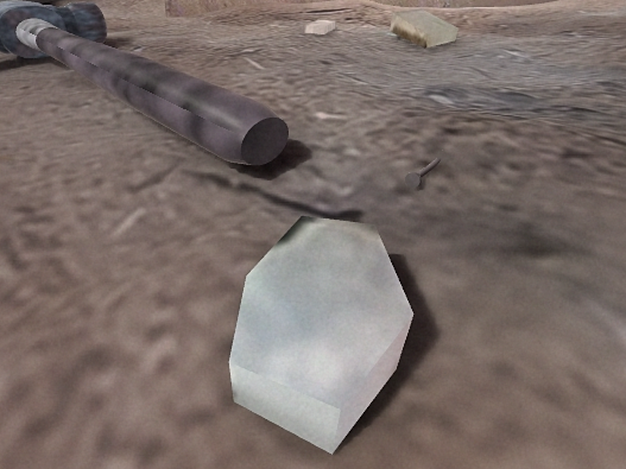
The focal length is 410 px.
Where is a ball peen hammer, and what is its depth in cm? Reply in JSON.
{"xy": [121, 71], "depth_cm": 17.1}
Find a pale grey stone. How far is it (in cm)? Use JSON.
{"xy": [318, 310], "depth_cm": 7.4}
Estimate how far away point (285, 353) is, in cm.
6.8
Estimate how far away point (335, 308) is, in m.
0.074
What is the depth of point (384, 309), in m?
0.072
